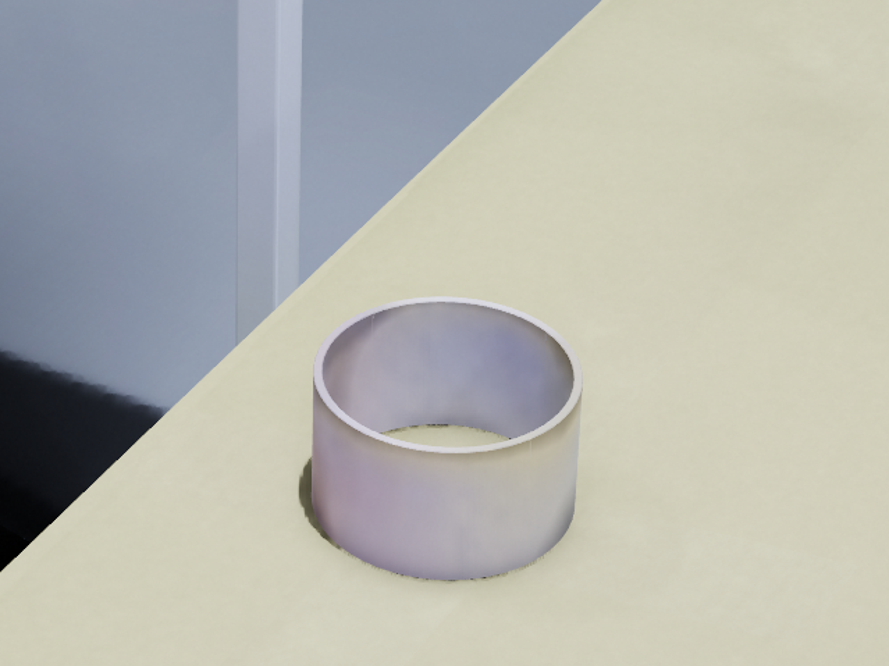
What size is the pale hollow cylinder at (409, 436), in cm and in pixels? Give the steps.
Real span ≈ 8.1 cm
Edge pixels: (311, 435), (578, 440)
Span in the image = √((578 − 311)² + (440 − 435)²) = 267 px
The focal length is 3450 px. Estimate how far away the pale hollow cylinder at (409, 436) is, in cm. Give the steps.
Depth = focal length × real span ÷ span in the image = 3450 × 8.1 ÷ 267 = 104.7 cm
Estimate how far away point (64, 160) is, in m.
2.86
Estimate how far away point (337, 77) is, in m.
2.98
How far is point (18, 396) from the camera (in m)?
2.57
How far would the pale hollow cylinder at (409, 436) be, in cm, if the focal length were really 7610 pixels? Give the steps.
Depth = focal length × real span ÷ span in the image = 7610 × 8.1 ÷ 267 = 230.9 cm
